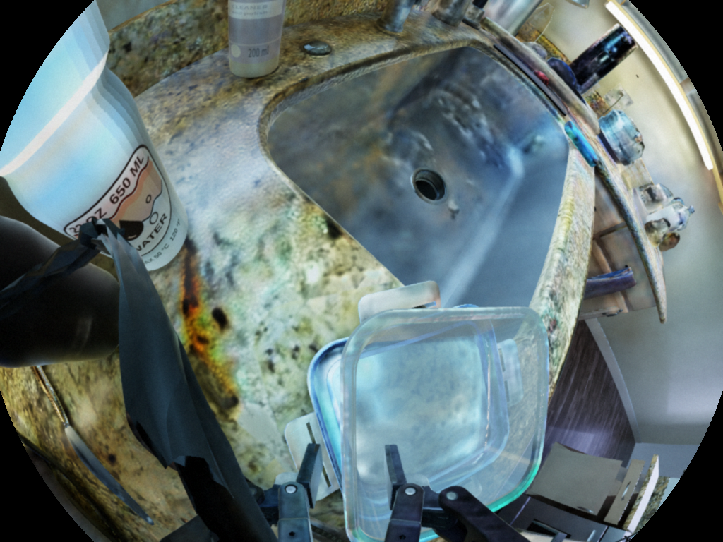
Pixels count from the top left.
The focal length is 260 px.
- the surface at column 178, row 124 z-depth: 19.0 cm
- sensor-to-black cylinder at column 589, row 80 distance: 56.3 cm
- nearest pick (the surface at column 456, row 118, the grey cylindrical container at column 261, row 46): the grey cylindrical container at column 261, row 46
